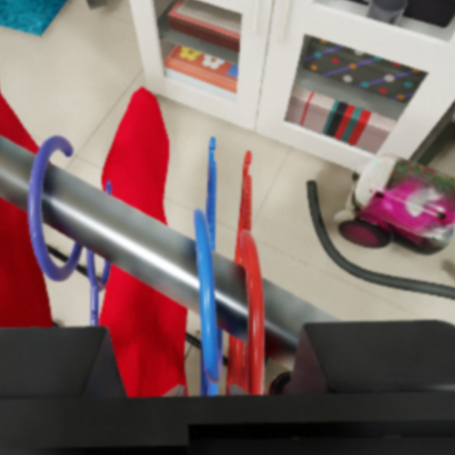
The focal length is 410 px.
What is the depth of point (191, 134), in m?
1.337
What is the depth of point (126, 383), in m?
0.247
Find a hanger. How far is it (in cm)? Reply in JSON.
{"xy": [203, 252], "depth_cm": 13.6}
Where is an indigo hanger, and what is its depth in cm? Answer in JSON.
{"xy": [54, 271], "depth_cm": 16.8}
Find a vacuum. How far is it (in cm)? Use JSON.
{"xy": [405, 214], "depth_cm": 96.1}
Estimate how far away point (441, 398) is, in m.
0.039
